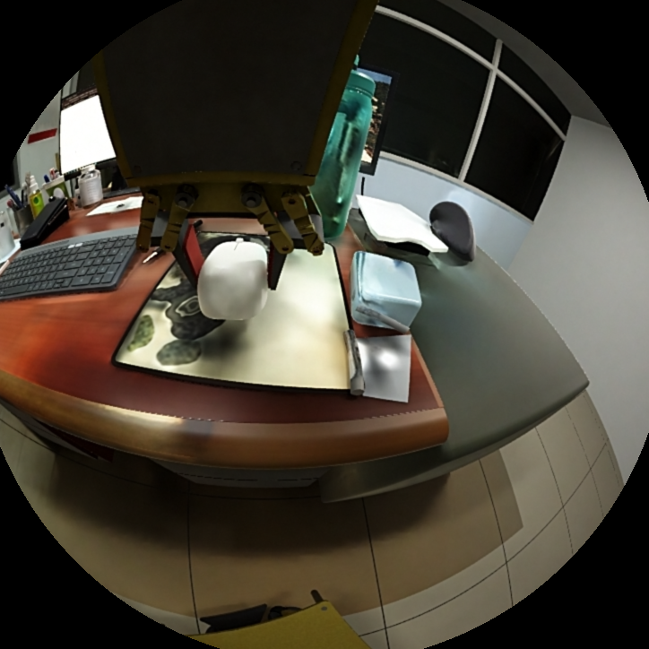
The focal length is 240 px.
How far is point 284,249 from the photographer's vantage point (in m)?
0.143

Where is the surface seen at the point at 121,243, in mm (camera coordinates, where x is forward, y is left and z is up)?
(229, 277, 108)

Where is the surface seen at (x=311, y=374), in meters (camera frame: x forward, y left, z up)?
(0.176, 0.010, -0.037)

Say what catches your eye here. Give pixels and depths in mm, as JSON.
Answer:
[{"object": "white computer mouse", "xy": [233, 263], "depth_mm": 165}, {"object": "white card", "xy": [382, 374], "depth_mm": 189}, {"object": "white papers", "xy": [411, 231], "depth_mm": 466}, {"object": "white supplement bottle", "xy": [90, 191], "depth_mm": 325}, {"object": "dark grey keyboard", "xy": [66, 276], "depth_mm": 173}, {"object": "dark rounded disc", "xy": [458, 223], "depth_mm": 540}]

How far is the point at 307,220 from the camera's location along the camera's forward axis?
119 millimetres

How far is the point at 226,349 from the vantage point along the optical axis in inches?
6.92

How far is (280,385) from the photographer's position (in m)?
0.163

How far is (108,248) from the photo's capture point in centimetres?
21.9

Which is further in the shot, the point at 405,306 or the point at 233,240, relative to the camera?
the point at 233,240

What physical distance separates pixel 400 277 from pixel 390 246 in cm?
28.8

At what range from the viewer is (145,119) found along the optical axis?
0.149 ft

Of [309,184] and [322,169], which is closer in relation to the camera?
[309,184]

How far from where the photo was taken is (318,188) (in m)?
0.286

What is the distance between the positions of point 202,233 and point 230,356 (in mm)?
231

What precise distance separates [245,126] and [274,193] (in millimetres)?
43

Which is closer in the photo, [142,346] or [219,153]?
[219,153]

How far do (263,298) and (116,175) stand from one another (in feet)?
2.421

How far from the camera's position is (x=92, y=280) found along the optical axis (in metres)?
0.182
